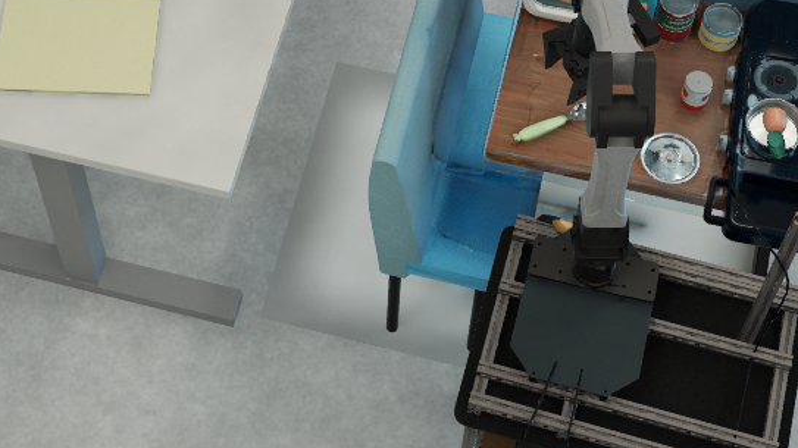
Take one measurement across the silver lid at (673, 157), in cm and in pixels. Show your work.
Real span: about 10.0 cm
Edge pixels: (639, 157), (699, 157)
Span in pixels = 699 - 639 = 60 px
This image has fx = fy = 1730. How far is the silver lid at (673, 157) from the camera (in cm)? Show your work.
Depth = focal length * real span / span in pixels = 1730 * 10.0 / 60 = 288.3 cm
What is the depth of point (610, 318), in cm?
270.7
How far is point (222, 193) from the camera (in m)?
2.897
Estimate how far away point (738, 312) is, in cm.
276.6
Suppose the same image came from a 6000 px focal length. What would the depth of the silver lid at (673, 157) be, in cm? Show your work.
Depth = focal length * real span / span in pixels = 6000 * 10.0 / 60 = 1000.0 cm
